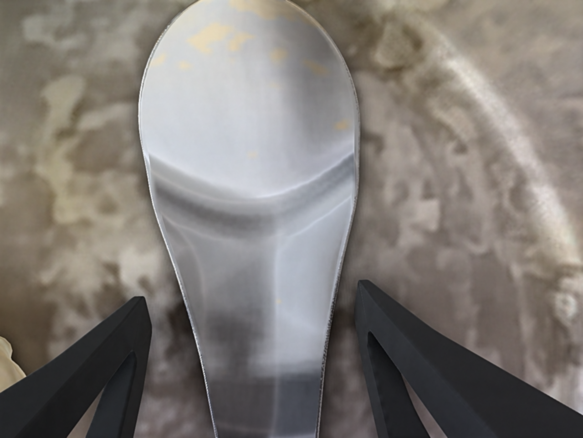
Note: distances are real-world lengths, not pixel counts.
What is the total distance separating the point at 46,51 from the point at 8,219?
53mm

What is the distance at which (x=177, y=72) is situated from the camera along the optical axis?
104mm

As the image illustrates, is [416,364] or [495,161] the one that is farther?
[495,161]

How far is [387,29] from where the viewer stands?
12.5cm

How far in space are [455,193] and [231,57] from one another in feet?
0.268

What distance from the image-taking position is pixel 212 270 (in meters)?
0.115

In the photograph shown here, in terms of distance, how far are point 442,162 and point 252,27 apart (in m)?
0.073

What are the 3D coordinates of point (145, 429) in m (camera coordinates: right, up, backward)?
(-0.044, -0.063, -0.116)

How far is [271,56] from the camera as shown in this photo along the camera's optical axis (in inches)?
4.09

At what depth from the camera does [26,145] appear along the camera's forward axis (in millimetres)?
118

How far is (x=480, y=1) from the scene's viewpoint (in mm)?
102

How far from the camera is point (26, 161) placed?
0.386 feet

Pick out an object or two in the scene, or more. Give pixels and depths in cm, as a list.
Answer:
- silver metal spoon (250, 252): 11.7 cm

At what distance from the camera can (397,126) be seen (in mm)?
126

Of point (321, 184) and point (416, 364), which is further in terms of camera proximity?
point (321, 184)

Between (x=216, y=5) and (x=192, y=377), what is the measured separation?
105 mm

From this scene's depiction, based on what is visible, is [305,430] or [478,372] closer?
[478,372]

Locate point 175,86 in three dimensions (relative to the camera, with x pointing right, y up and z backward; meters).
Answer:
(-0.032, 0.036, -0.106)
